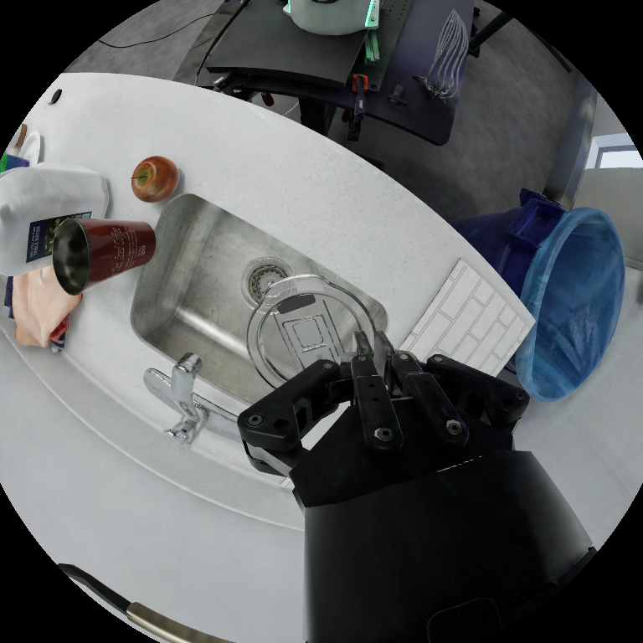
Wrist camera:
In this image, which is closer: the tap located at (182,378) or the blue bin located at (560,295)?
The tap.

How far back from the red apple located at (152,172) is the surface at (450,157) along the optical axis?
Approximately 75.3 cm.

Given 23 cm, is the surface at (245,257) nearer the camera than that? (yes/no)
No.

